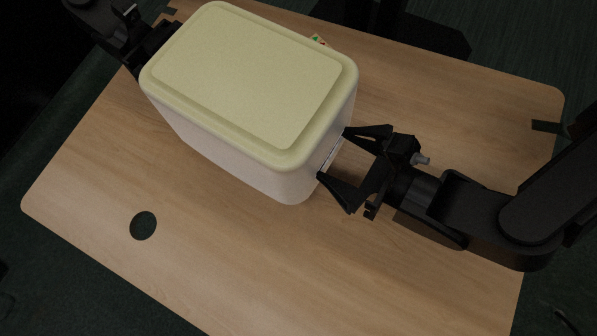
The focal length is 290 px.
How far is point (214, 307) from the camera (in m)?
0.43
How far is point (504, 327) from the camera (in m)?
0.38
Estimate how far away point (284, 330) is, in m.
0.41
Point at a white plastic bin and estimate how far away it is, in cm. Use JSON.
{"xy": [254, 91], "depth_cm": 32.8}
